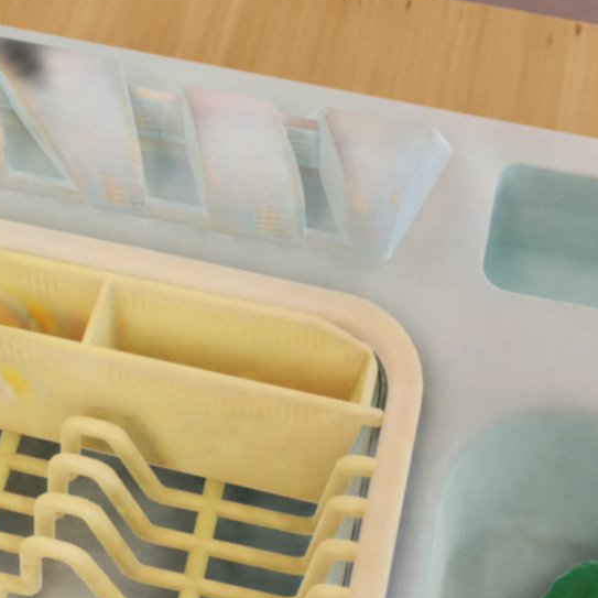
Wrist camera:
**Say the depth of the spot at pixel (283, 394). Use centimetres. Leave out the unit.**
25.2

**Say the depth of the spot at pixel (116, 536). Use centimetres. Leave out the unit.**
26.3

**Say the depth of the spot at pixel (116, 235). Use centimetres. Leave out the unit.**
27.6

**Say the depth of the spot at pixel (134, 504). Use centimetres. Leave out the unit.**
27.0

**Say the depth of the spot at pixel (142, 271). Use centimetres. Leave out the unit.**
26.4

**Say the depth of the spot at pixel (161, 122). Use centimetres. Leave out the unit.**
28.3

